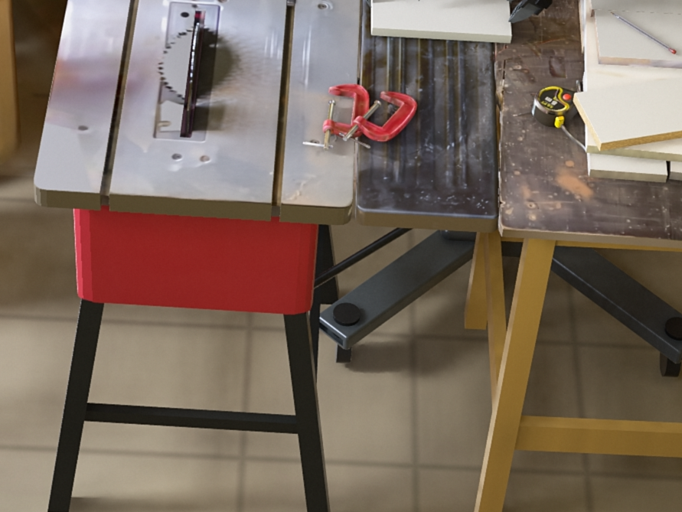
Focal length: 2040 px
Quick check: how far is the table saw located at 174,104 from the white panel located at 484,8 in m? Reply in plain English.

Somewhere around 0.59 meters.

What's the range from the camera to the white panel located at 484,8 in m? Reply in plain English.

3.58 meters or so.

What's the distance from my viewpoint to the point at 475,128 in m? Reply in plain English.

It's about 3.40 meters away.

How far does the table saw located at 174,104 lie from the point of view of this shot in m? Reply in plain English.

The depth is 3.39 meters.

Give me the range from the camera to the point at 556,122. [m] Reply in plain English.

Somewhere near 3.39 meters.

In the actual world, the point at 475,128 is how far from the point at 260,283 in m? Reply in plain English.

Around 0.45 meters, point to point.

